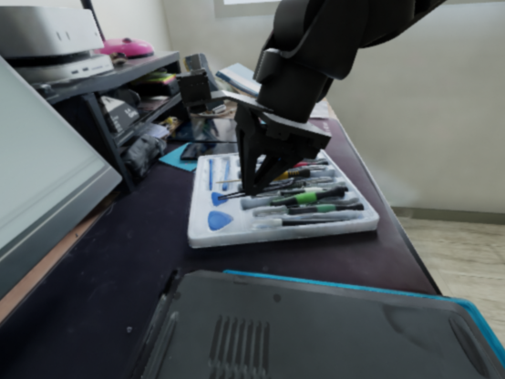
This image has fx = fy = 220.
The white tool tray near (202,202) has a depth from the camera of 298 millimetres.
From the lens, the black tablet is about 513 millimetres away.
The grey zip pouch is approximately 55 millimetres in width.
